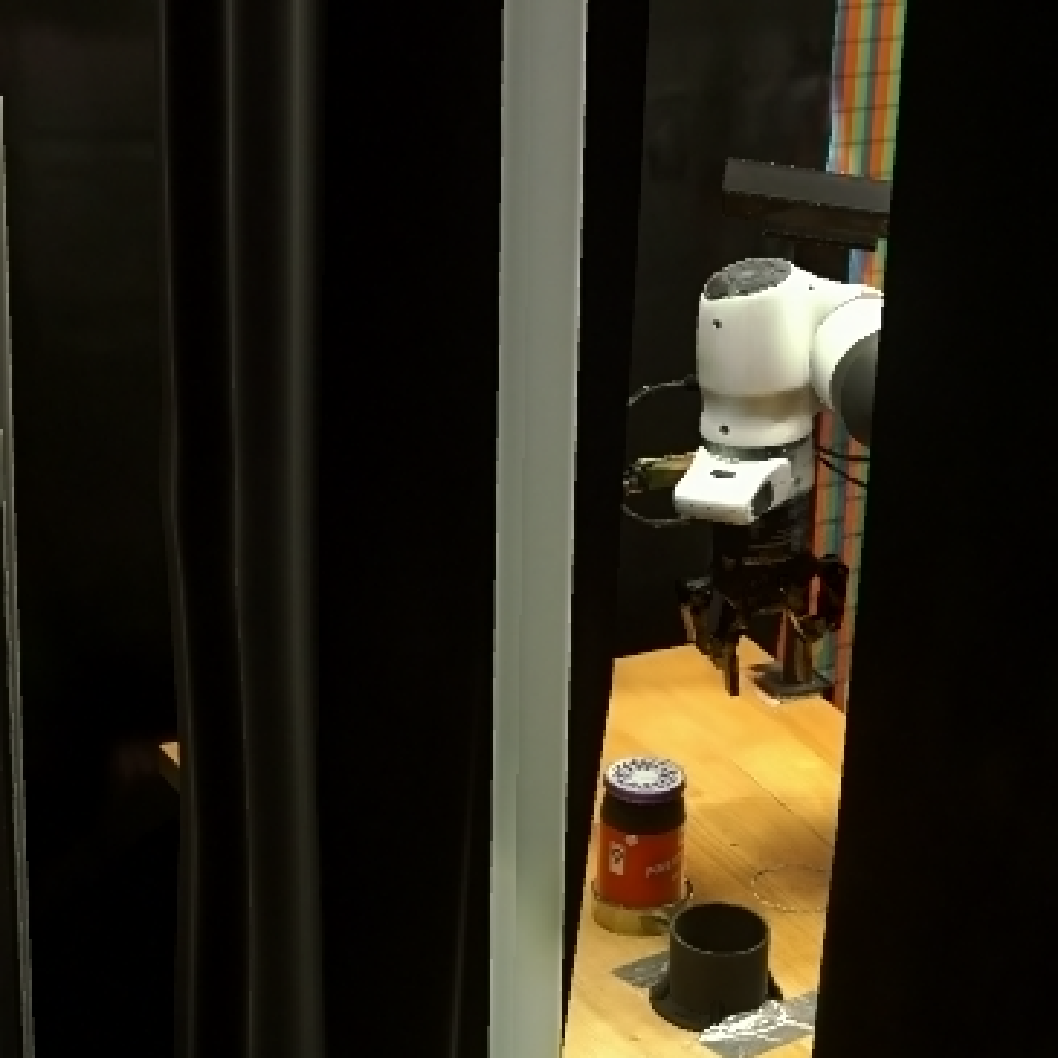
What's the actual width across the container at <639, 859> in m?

0.07 m

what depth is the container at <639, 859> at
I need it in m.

2.76 m

